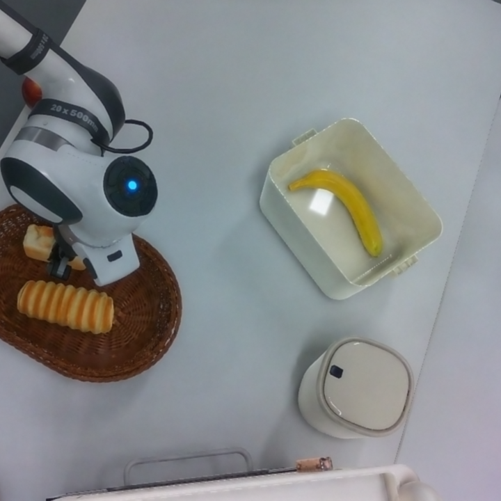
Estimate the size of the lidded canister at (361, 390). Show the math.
Actual size ≈ 16.0 cm
Endpoints: (305, 372), (410, 407)
Size in pixels = sqrt((410 - 305)^2 + (407 - 372)^2) = 111 px
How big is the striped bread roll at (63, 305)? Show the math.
Actual size ≈ 15.1 cm
Endpoints: (17, 296), (113, 315)
Size in pixels = sqrt((113 - 17)^2 + (315 - 296)^2) = 98 px
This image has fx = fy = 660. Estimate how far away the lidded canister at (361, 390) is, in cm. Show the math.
Distance from the camera = focal length * actual size / size in pixels = 660 * 16.0 / 111 = 95.1 cm
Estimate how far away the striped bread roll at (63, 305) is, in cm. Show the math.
Distance from the camera = focal length * actual size / size in pixels = 660 * 15.1 / 98 = 101.7 cm
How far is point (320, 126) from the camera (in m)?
1.22
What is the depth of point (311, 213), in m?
1.16
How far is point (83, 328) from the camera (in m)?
1.02
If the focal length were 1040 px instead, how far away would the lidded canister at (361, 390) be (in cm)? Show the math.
Distance from the camera = focal length * actual size / size in pixels = 1040 * 16.0 / 111 = 149.9 cm
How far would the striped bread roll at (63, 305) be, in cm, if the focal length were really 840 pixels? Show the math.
Distance from the camera = focal length * actual size / size in pixels = 840 * 15.1 / 98 = 129.4 cm
